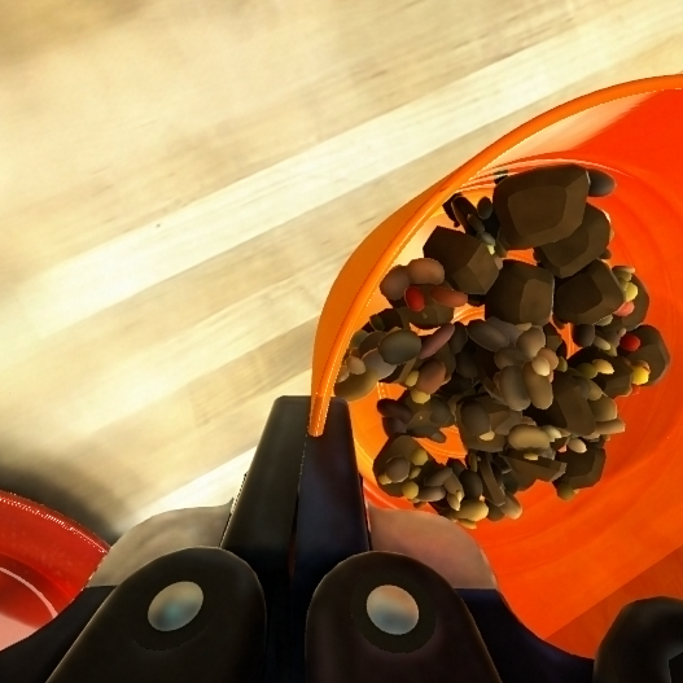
camera range to the spot at pixel (576, 482): 124 mm
viewer distance to the spot at pixel (49, 534): 199 mm
the spot at pixel (77, 220) distance from viewpoint: 185 mm
the spot at pixel (354, 42) distance from viewpoint: 196 mm
camera-to-spot at pixel (68, 467) distance: 216 mm
the spot at pixel (467, 47) distance to camera: 211 mm
the spot at pixel (22, 410)–the spot at pixel (68, 467) distance: 37 mm
